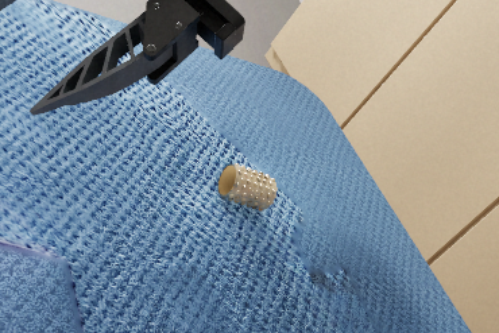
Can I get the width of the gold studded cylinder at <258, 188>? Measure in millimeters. about 24 mm
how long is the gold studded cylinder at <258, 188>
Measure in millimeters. about 39 mm
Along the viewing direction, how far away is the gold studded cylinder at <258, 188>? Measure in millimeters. about 465 mm
